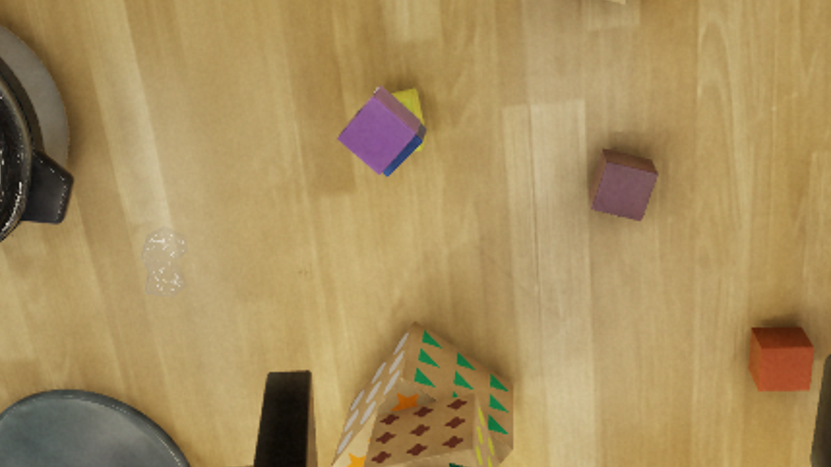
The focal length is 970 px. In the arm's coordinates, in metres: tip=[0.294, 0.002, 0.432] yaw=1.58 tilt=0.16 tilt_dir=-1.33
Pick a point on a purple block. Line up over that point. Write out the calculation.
Purple block: at (374, 126)
Where the gripper would land: (529, 48)
Offset right in the picture ≈ -0.067 m
Offset up in the picture ≈ -0.020 m
Picture right, in the arm's axes = (cos(yaw), sin(yaw)) = (cos(1.58), sin(1.58)) = (-0.009, 1.000)
Picture up, in the arm's axes = (-sin(yaw), cos(yaw)) = (-1.000, -0.009)
Move = offset right · picture right + offset up · picture up = -0.067 · (-0.009, 1.000) + (-0.020) · (-1.000, -0.009) = (0.021, -0.067) m
Goal = tip + move = (0.294, 0.002) + (0.021, -0.067) = (0.315, -0.065) m
Distance to move = √(0.021² + (-0.067)²) = 0.070 m
Lined up before moving (within 0.02 m)? 0.070 ≥ 0.02, so no
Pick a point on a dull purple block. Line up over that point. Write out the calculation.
Dull purple block: at (634, 185)
Where the gripper would land: (529, 48)
Offset right in the picture ≈ 0.052 m
Offset up in the picture ≈ -0.060 m
Picture right, in the arm's axes = (cos(yaw), sin(yaw)) = (cos(1.58), sin(1.58)) = (-0.009, 1.000)
Picture up, in the arm's axes = (-sin(yaw), cos(yaw)) = (-1.000, -0.009)
Move = offset right · picture right + offset up · picture up = 0.052 · (-0.009, 1.000) + (-0.060) · (-1.000, -0.009) = (0.060, 0.053) m
Goal = tip + move = (0.294, 0.002) + (0.060, 0.053) = (0.354, 0.055) m
Distance to move = √(0.060² + 0.053²) = 0.080 m
Lined up before moving (within 0.02 m)? 0.080 ≥ 0.02, so no
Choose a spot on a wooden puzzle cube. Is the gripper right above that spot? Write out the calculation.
Wooden puzzle cube: at (436, 429)
Where the gripper would land: (529, 48)
Offset right in the picture ≈ -0.038 m
Offset up in the picture ≈ -0.161 m
Picture right, in the arm's axes = (cos(yaw), sin(yaw)) = (cos(1.58), sin(1.58)) = (-0.009, 1.000)
Picture up, in the arm's axes = (-sin(yaw), cos(yaw)) = (-1.000, -0.009)
Move = offset right · picture right + offset up · picture up = -0.038 · (-0.009, 1.000) + (-0.161) · (-1.000, -0.009) = (0.161, -0.037) m
Goal = tip + move = (0.294, 0.002) + (0.161, -0.037) = (0.455, -0.035) m
Distance to move = √(0.161² + (-0.037)²) = 0.165 m
Lined up (within 0.02 m)? 0.165 ≥ 0.02, so no
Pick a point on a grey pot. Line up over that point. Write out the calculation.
Grey pot: at (33, 111)
Where the gripper would land: (529, 48)
Offset right in the picture ≈ -0.244 m
Offset up in the picture ≈ -0.021 m
Picture right, in the arm's axes = (cos(yaw), sin(yaw)) = (cos(1.58), sin(1.58)) = (-0.009, 1.000)
Picture up, in the arm's axes = (-sin(yaw), cos(yaw)) = (-1.000, -0.009)
Move = offset right · picture right + offset up · picture up = -0.244 · (-0.009, 1.000) + (-0.021) · (-1.000, -0.009) = (0.023, -0.244) m
Goal = tip + move = (0.294, 0.002) + (0.023, -0.244) = (0.317, -0.242) m
Distance to move = √(0.023² + (-0.244)²) = 0.245 m
Lined up before moving (within 0.02 m)? 0.245 ≥ 0.02, so no
